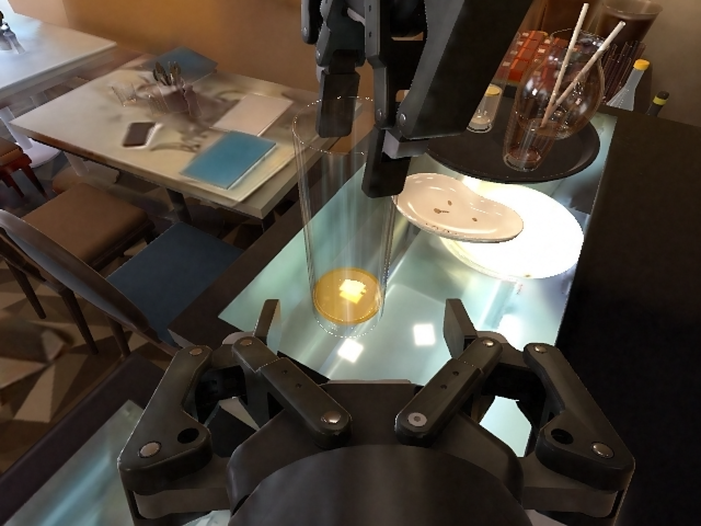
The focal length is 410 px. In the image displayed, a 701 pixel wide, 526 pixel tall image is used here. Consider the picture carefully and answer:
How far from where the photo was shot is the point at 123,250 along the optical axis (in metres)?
1.72

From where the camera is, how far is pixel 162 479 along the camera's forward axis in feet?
0.36

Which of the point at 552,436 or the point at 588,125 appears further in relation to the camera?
the point at 588,125

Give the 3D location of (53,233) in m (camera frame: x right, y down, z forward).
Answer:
(-1.200, -0.117, 1.655)

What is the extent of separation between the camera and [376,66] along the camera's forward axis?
169 mm

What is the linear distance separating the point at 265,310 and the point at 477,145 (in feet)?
2.20

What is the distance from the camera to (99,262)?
1641 millimetres

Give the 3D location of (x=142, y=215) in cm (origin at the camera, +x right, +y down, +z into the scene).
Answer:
(-88.5, -20.3, 174.9)

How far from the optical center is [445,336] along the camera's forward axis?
0.678ft

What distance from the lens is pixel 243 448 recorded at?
118 millimetres

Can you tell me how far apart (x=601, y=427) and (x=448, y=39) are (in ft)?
0.42

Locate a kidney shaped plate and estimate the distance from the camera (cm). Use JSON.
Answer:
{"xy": [500, 221], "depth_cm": 59.8}

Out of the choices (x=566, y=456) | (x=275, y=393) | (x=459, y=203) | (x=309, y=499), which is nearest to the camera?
(x=309, y=499)

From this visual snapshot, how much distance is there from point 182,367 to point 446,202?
0.54 metres

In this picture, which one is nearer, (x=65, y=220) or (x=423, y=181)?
(x=423, y=181)

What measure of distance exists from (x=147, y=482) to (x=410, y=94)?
15.0 centimetres

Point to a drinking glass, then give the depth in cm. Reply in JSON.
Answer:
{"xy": [544, 119], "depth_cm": 69.2}

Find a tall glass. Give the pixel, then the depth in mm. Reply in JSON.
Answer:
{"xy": [348, 243], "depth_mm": 238}

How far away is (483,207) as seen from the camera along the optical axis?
61.7 cm

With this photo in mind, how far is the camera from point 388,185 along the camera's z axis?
20.5 centimetres

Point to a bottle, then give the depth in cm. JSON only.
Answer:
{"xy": [621, 101], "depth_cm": 108.5}
